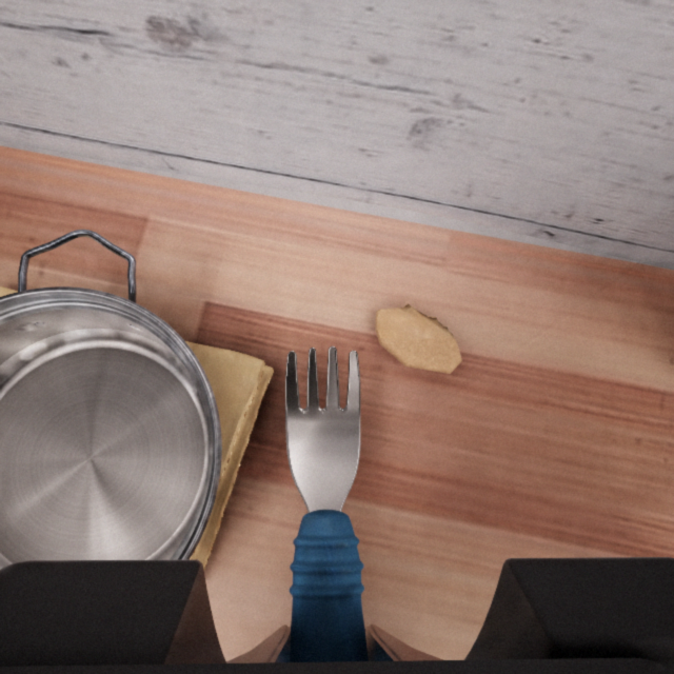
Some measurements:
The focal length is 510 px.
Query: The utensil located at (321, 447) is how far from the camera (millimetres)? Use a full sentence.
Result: The utensil located at (321, 447) lies at roughly 162 mm from the camera.
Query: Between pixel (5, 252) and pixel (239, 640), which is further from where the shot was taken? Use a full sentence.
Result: Looking at pixel (239, 640) and pixel (5, 252), the one further back is pixel (5, 252).
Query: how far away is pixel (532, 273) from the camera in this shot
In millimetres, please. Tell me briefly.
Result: From the lens, pixel (532, 273) is about 204 mm away.
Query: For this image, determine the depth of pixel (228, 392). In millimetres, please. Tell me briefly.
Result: The picture puts pixel (228, 392) at a depth of 178 mm.
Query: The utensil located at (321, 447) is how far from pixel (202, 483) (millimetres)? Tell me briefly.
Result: Pixel (202, 483) and the utensil located at (321, 447) are 42 mm apart.
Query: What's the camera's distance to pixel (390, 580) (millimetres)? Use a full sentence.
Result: In this image, the depth of pixel (390, 580) is roughly 172 mm.
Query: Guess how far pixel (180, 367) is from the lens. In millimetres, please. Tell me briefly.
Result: The depth of pixel (180, 367) is 178 mm.
